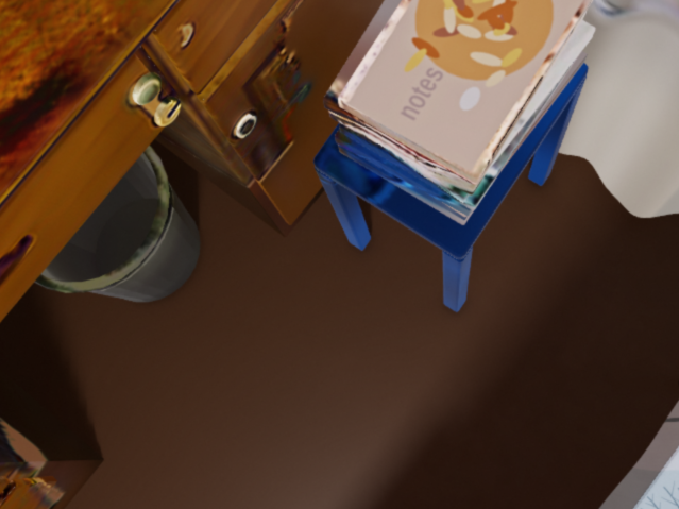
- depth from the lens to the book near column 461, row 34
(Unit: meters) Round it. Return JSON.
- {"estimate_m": 0.90}
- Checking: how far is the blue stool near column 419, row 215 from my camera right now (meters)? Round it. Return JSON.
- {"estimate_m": 1.06}
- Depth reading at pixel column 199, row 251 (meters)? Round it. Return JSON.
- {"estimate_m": 1.55}
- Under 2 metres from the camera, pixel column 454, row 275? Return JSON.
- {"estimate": true}
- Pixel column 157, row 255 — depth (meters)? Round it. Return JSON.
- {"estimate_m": 1.32}
